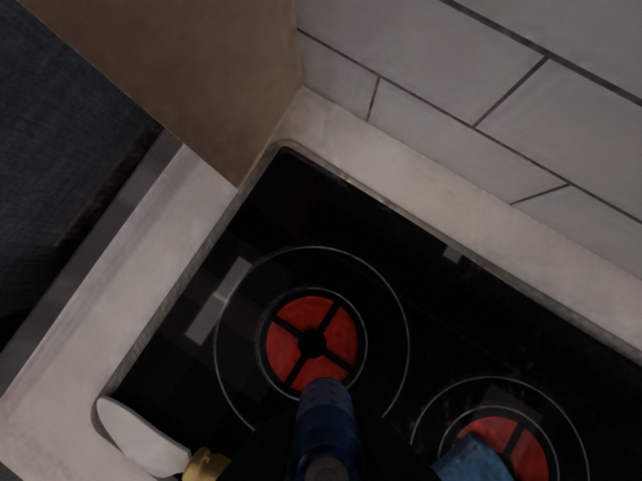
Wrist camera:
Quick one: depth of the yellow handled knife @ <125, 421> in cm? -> Around 12.2 cm.
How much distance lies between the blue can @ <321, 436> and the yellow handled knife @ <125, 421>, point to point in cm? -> Around 12.1 cm.
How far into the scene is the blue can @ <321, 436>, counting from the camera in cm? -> Around 6.7 cm.
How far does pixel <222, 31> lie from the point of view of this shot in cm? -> Around 7.9 cm.
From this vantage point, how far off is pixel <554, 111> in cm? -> Around 8.3 cm.
